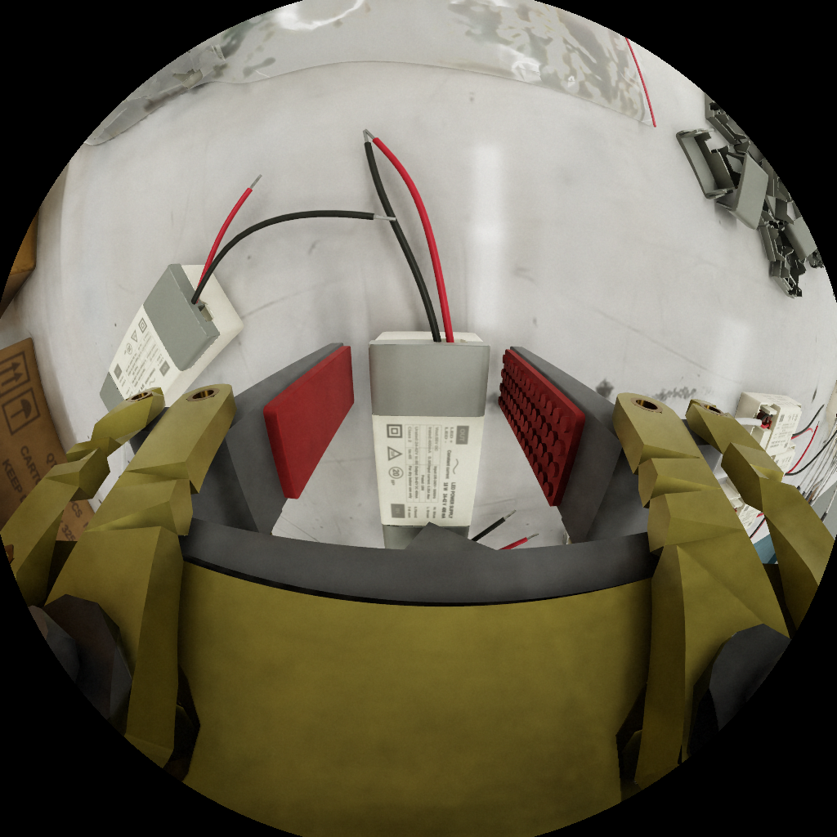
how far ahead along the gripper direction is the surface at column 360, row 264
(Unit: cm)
Roughly 2.0 cm.
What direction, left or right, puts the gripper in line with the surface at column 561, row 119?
Right, as far as I can tell.
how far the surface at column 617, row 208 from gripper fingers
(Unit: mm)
About 116 mm straight-line.
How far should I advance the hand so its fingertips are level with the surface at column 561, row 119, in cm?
I'd say 2.0 cm.
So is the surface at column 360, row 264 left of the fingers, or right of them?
Pretty sure it's left.
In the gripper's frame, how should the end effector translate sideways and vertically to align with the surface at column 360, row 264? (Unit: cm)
Move the gripper 2.7 cm to the left and 4.1 cm up.
